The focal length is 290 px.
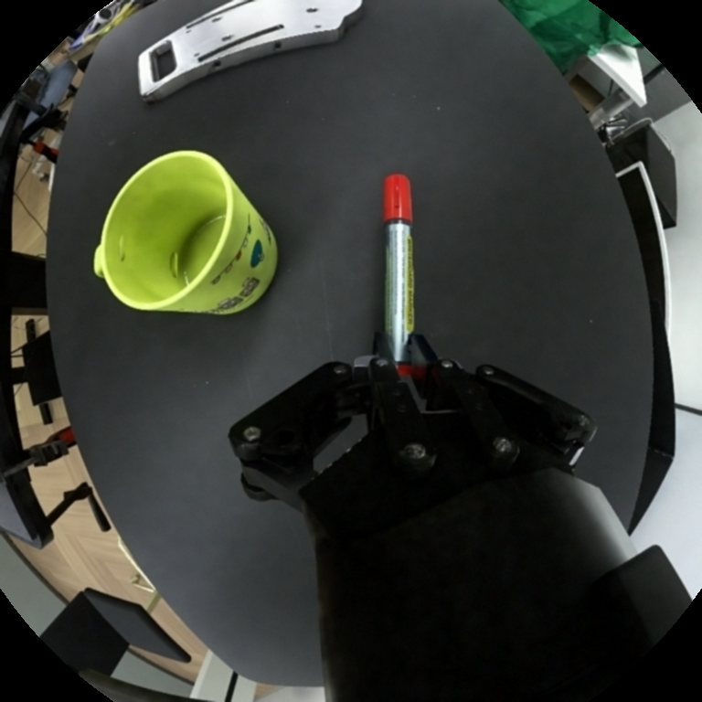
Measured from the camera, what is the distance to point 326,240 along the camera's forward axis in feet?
0.679

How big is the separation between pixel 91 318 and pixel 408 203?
30.1cm

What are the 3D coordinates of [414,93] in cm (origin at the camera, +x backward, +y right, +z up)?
(-19.5, 6.0, 24.2)

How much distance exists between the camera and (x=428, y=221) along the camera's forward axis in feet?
0.678

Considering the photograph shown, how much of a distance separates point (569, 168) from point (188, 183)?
34.5cm

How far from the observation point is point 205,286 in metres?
0.123

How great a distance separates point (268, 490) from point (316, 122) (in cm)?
26.7

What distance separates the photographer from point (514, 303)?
213 millimetres

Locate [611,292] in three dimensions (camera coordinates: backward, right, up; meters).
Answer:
(-0.214, 0.270, 0.061)

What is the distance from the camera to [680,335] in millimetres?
490

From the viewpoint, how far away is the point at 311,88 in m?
0.193

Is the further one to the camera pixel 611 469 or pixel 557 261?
pixel 611 469

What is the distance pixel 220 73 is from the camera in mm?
187

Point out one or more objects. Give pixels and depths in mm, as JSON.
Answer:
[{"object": "marker", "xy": [393, 241], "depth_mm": 161}, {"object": "silver metal plate", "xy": [190, 65], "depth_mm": 166}, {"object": "yellow green cup", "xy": [153, 236], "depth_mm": 155}]

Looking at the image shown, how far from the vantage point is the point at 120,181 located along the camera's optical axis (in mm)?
196

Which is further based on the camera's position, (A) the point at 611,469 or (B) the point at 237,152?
(A) the point at 611,469

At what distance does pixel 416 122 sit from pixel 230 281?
21.3 centimetres
